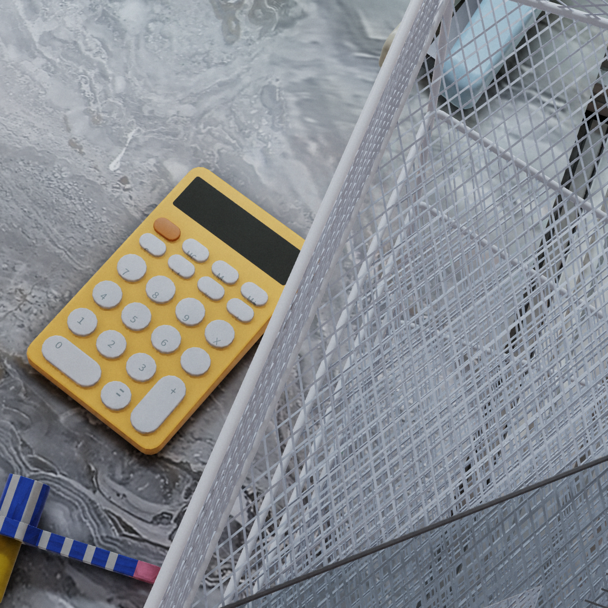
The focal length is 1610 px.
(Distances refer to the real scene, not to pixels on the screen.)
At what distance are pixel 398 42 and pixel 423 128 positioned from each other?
5.00 inches

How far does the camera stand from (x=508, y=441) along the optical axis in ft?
1.69

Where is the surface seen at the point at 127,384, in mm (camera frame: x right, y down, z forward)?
(-88, 40, 799)

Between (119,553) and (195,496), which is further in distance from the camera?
(119,553)

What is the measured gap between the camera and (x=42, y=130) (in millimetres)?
867

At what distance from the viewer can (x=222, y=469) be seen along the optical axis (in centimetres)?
36.5

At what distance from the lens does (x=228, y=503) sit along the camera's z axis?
1.293 feet

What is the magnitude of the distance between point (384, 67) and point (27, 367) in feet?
1.48

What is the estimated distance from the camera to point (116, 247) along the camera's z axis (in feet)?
2.76

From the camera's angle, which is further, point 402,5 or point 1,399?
point 402,5

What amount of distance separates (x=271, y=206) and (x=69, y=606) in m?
0.24

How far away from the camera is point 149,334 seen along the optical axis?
809mm

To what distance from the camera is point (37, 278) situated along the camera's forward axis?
831 millimetres

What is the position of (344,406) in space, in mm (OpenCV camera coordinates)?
(12, 31, 491)

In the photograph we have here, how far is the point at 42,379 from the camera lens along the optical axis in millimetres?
808

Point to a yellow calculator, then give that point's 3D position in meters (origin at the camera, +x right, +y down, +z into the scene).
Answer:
(174, 345), at (-0.065, 0.021, 0.806)

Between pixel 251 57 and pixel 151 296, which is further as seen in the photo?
pixel 251 57

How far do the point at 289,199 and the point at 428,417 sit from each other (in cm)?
37.2
